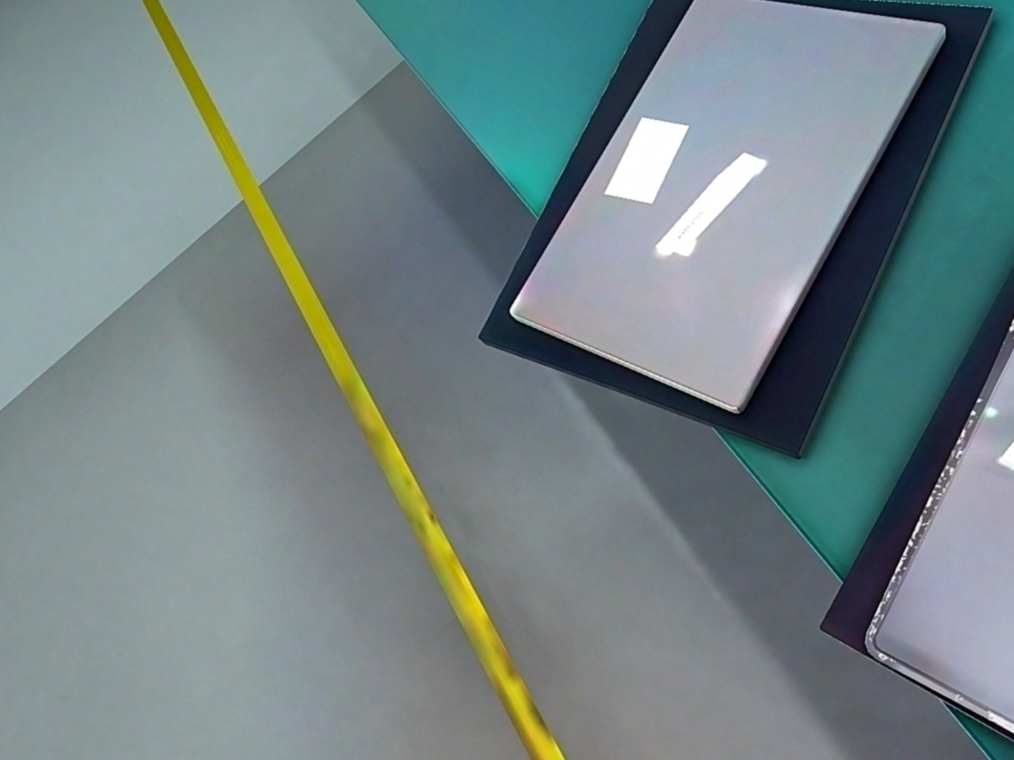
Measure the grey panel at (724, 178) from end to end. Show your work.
Real span ≈ 37.0 cm
Opposite edges: (623, 366), (818, 7)
Span in pixels = √((818 − 623)² + (366 − 7)²) = 409 px
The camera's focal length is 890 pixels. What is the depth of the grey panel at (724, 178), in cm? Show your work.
Distance = focal length × real span ÷ span in pixels = 890 × 37.0 ÷ 409 = 80.5 cm
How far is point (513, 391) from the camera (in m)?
1.702
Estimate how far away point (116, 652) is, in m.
1.878
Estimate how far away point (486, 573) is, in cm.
157.6
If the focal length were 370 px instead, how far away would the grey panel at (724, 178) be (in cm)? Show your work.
Distance = focal length × real span ÷ span in pixels = 370 × 37.0 ÷ 409 = 33.5 cm
